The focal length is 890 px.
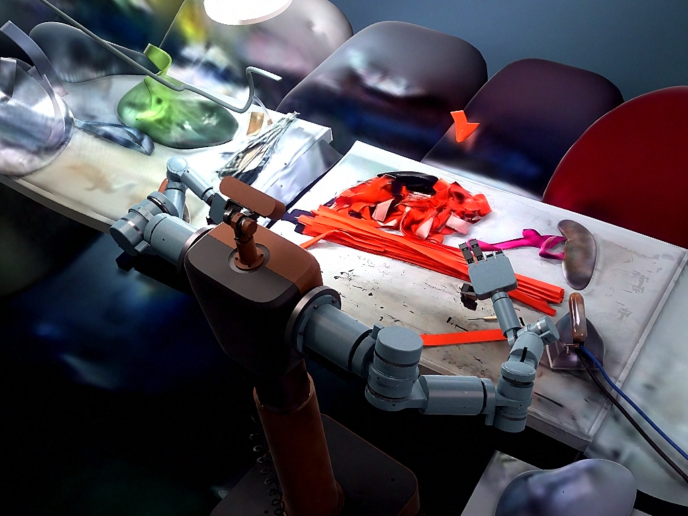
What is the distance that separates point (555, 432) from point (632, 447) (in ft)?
0.608

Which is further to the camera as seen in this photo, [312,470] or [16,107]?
[16,107]

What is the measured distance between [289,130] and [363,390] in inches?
39.28

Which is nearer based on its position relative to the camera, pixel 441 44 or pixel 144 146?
pixel 144 146

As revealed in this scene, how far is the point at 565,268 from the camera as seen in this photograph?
250.9 centimetres

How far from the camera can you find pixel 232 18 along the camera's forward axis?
2381mm

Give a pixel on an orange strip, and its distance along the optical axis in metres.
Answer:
[322, 207], 2.772 metres

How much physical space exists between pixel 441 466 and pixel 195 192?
4.213 ft

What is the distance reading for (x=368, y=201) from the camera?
2743 millimetres

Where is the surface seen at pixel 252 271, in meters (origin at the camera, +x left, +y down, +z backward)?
(0.197, 0.028, -1.905)

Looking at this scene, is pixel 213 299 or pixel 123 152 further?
pixel 123 152

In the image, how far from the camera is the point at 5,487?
3.162 metres

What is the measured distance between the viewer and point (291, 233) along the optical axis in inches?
107.86

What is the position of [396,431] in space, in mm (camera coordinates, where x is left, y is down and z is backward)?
(-188, 618, -3152)

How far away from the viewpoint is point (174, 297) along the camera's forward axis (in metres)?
3.727

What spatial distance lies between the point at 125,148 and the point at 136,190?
0.782ft

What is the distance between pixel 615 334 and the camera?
2340 millimetres

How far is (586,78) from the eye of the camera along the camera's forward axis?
11.291 ft
